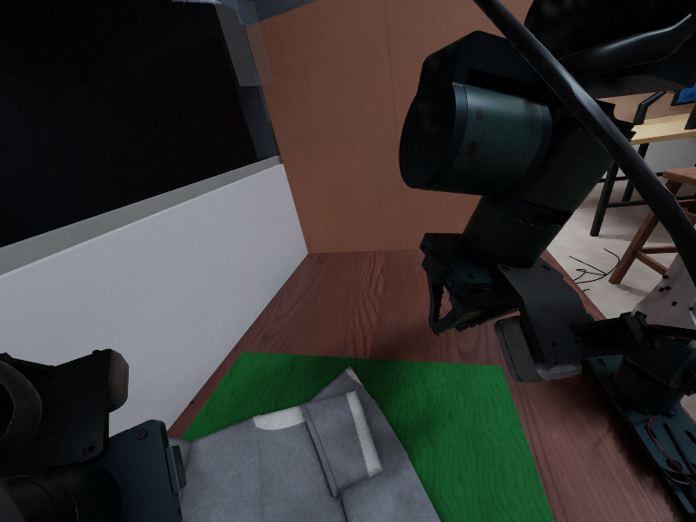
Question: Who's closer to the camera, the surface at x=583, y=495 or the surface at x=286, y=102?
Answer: The surface at x=583, y=495

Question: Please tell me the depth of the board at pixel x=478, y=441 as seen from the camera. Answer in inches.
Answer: About 11.5 in

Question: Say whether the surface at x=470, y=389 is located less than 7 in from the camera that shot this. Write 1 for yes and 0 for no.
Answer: 0

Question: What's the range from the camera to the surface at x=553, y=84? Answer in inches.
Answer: About 3.4 in

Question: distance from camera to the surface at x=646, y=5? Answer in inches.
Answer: About 4.4 in

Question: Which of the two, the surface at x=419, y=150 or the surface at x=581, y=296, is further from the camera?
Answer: The surface at x=581, y=296

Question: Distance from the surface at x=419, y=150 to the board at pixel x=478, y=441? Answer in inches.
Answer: About 12.7 in

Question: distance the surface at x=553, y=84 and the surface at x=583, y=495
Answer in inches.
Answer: About 18.5 in

